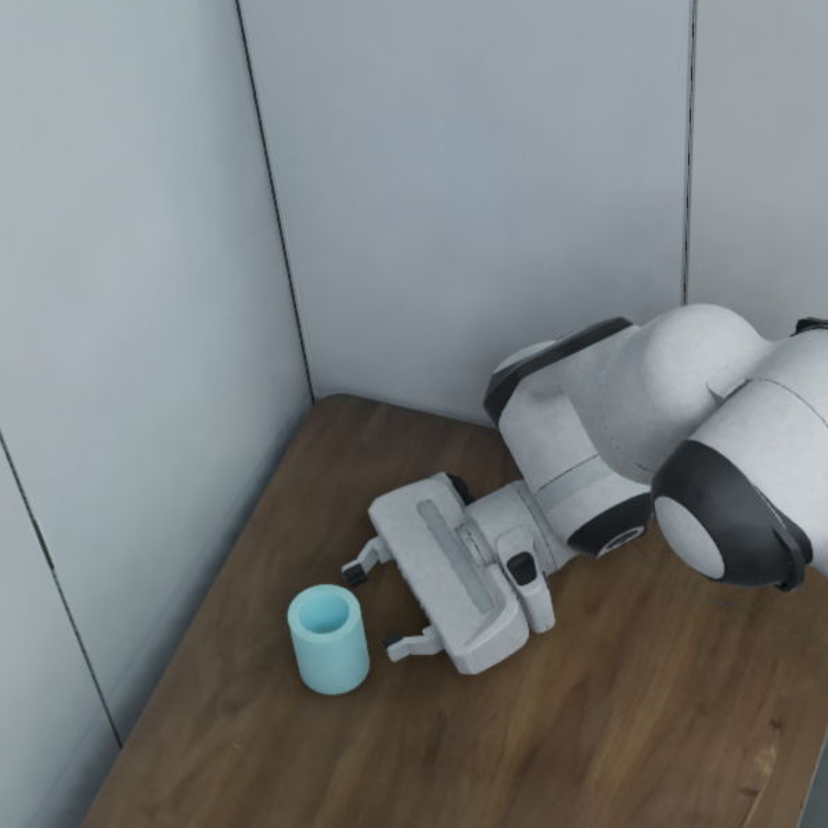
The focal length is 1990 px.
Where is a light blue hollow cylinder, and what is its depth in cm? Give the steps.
Pixel: (328, 634)
Endpoints: (318, 585), (339, 693)
Apparent span = sqrt((339 - 318)^2 + (693 - 585)^2) = 110 px
Physical span: about 10.0 cm
Depth = focal length * physical span / apparent span = 1990 * 10.0 / 110 = 180.9 cm
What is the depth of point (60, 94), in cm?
148.1
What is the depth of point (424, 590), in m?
1.742
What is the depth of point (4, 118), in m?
1.433
